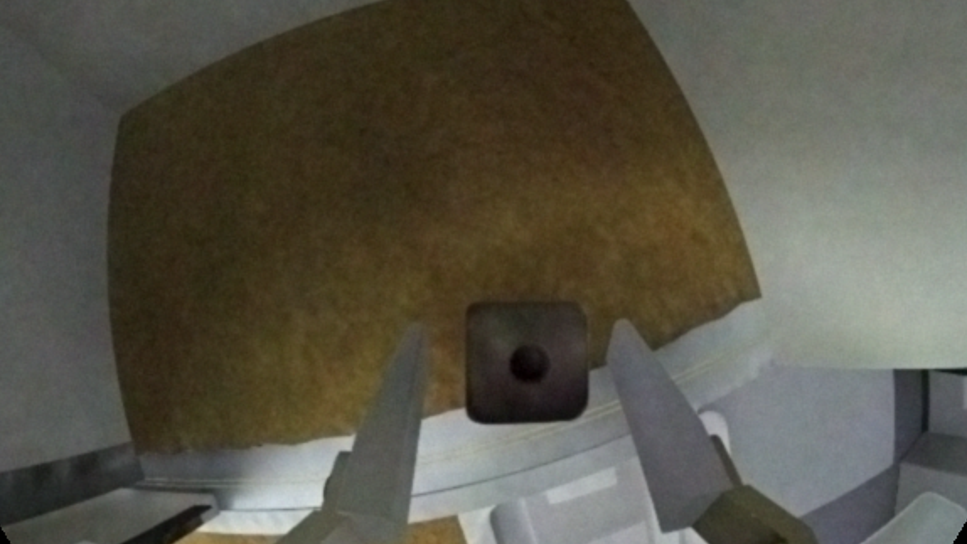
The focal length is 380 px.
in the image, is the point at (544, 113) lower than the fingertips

no

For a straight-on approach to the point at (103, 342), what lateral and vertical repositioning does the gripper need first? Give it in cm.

left by 30.4 / down by 6.8

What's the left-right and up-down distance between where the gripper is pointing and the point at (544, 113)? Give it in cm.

right by 2.8 / up by 5.4

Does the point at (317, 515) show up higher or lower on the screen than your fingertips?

lower

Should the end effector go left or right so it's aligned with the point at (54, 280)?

left

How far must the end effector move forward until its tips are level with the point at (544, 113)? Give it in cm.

15.5

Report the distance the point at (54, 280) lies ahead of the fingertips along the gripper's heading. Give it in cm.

2.8

